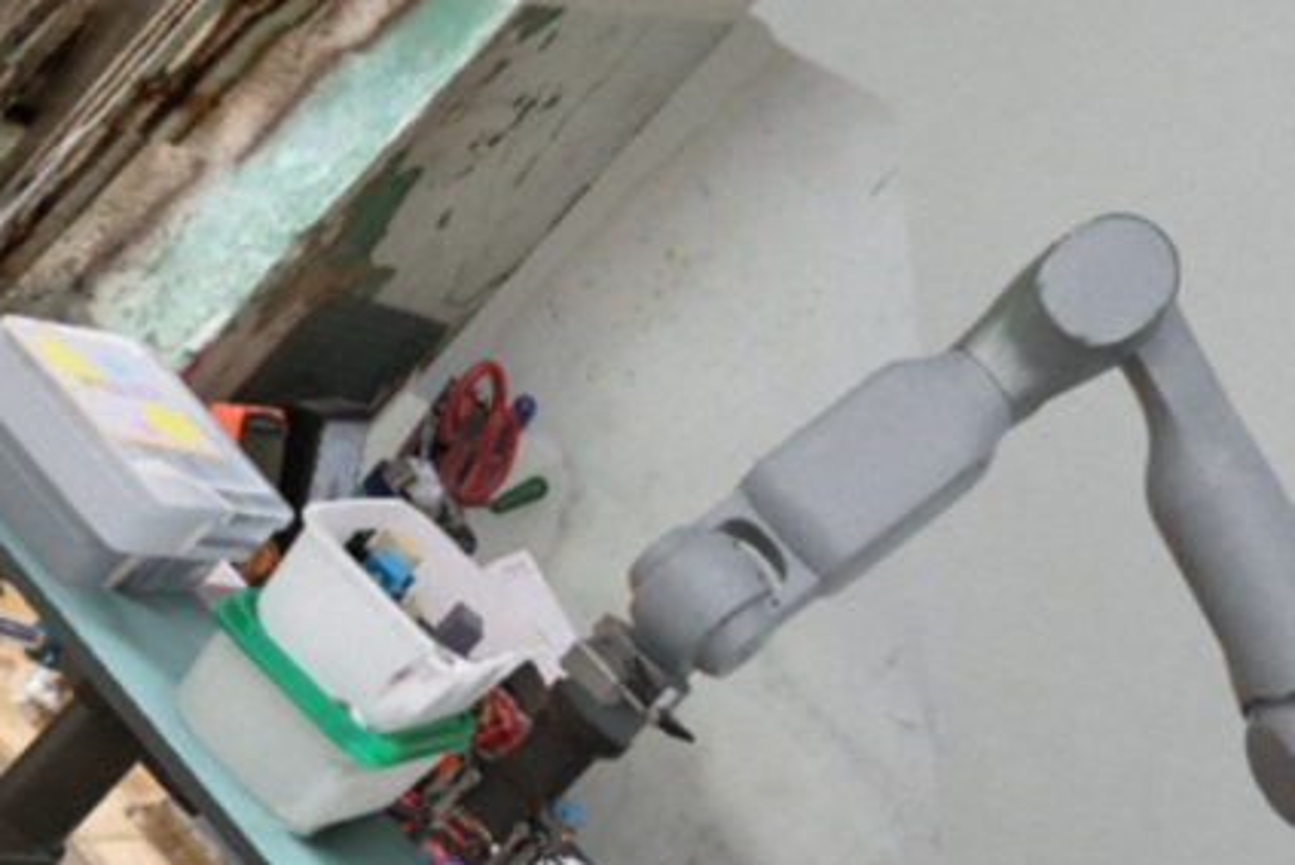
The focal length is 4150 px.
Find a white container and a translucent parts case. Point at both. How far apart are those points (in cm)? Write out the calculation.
White container: at (306, 780), depth ≈ 234.0 cm
Translucent parts case: at (142, 441), depth ≈ 242.8 cm
Offset across the image ≈ 21.9 cm
Depth offset = 242.8 - 234.0 = 8.8 cm
Straight-line distance = √(offset across the image² + depth offset²) = √(21.9² + 8.8²) = 23.6 cm
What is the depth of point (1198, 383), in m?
2.844
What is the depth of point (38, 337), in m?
2.440
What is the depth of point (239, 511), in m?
2.471
